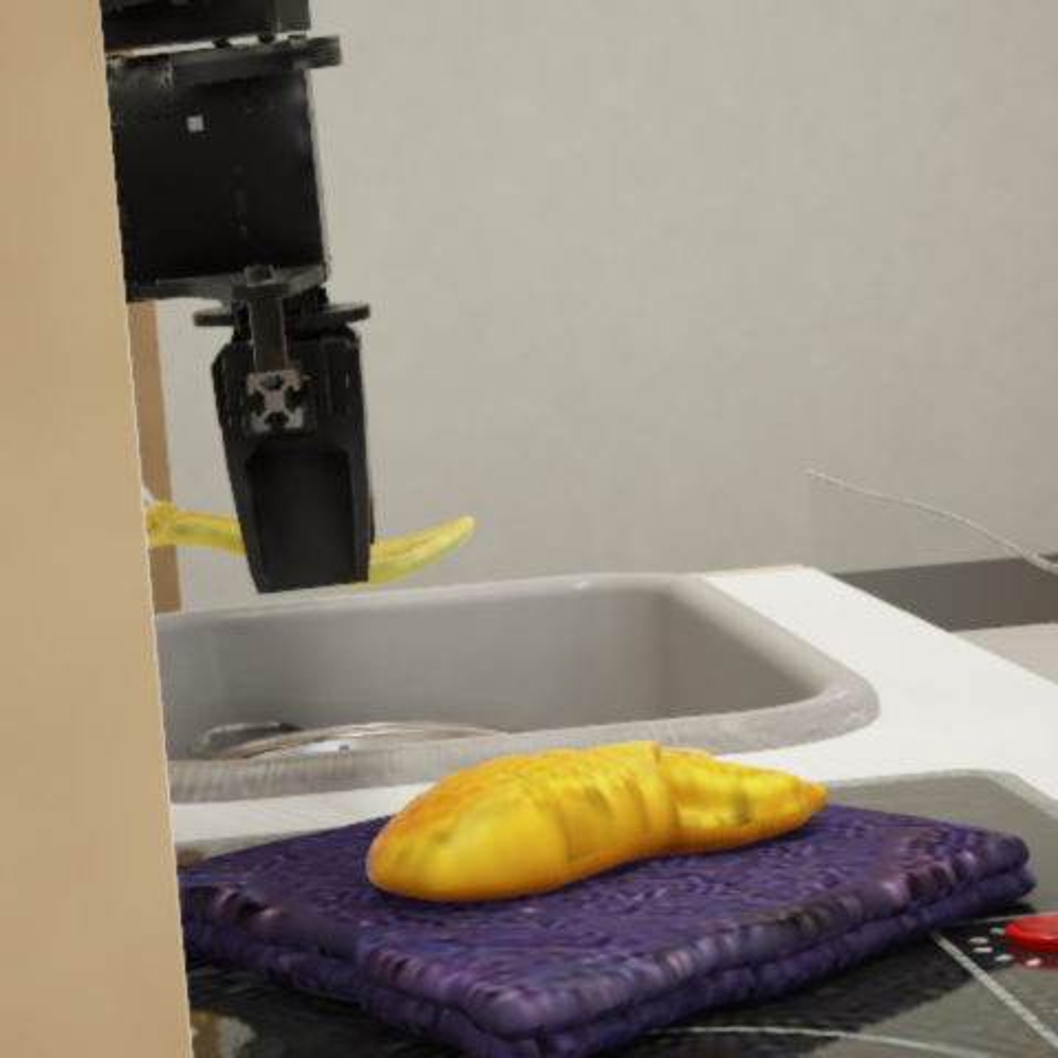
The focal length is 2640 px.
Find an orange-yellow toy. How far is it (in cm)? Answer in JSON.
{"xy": [607, 801], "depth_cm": 40.1}
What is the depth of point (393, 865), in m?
0.390
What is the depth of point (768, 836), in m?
0.411
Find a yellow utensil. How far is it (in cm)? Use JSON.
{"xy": [386, 556], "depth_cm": 54.6}
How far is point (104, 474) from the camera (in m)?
0.197
